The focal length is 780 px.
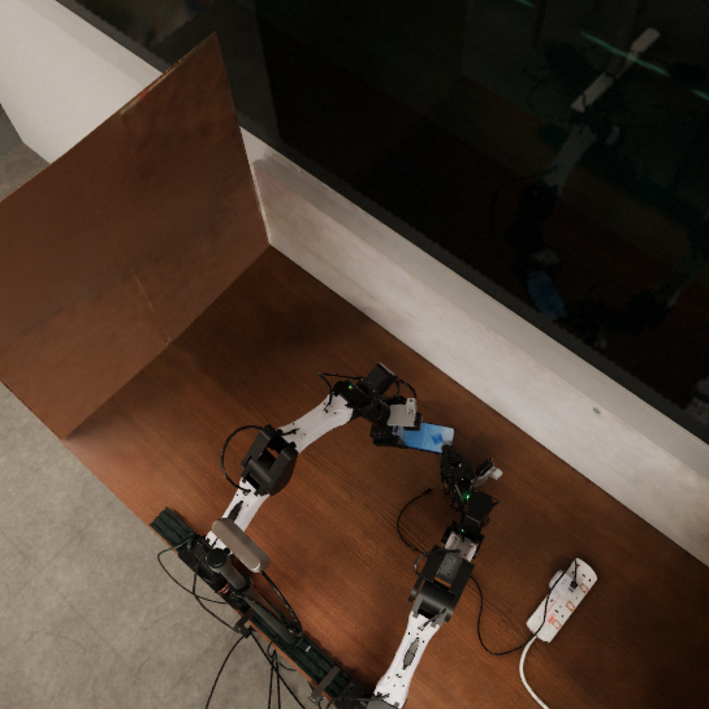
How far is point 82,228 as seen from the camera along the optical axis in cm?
166.1

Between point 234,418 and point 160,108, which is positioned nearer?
point 160,108

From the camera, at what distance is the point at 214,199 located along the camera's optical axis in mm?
1972

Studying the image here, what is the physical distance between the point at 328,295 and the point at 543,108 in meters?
1.088

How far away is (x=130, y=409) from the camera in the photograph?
2.096 meters

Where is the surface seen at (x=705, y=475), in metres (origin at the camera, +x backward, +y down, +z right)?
(-1.587, 0.246, 0.714)

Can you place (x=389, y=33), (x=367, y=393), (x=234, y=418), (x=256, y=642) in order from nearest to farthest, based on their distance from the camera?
(x=389, y=33), (x=367, y=393), (x=234, y=418), (x=256, y=642)

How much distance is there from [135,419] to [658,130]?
1.485 m

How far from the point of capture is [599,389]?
5.521 ft

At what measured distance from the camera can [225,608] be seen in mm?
2569

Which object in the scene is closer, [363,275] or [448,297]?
[448,297]

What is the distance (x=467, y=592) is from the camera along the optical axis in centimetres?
184.6

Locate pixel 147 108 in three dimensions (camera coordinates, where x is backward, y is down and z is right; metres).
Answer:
(-1.616, -0.506, -0.425)

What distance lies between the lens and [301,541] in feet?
6.286

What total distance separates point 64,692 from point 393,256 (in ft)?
5.720

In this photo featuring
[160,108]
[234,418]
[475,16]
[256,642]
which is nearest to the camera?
[475,16]

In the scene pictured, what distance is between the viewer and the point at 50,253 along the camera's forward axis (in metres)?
1.632

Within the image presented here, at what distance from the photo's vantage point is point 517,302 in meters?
1.705

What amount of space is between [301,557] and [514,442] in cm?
61.1

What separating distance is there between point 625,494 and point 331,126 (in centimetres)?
110.8

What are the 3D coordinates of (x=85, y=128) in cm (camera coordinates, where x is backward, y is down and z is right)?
(-276.1, -79.4, -94.5)

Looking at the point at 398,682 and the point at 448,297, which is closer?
the point at 398,682

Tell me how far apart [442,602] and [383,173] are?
90.6 centimetres
